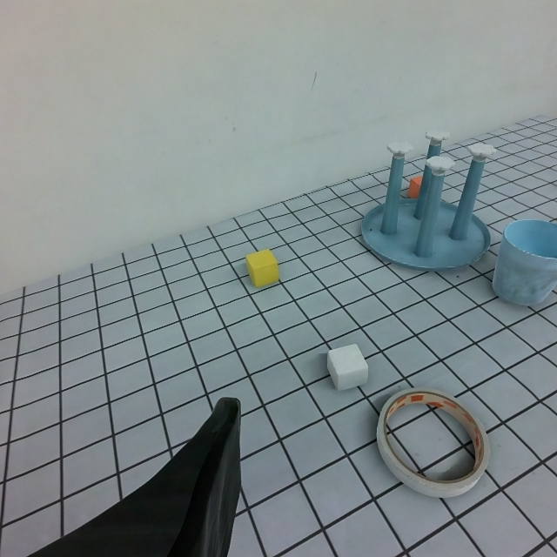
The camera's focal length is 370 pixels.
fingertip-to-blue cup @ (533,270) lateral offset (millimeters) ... 230 right
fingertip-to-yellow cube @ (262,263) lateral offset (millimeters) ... 63 left
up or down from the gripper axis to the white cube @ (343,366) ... down
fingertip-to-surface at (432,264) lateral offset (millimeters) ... 169 right
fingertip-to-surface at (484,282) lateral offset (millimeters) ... 223 right
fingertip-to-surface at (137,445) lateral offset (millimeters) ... 174 left
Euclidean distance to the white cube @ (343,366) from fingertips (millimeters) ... 256
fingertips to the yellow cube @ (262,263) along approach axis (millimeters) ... 381
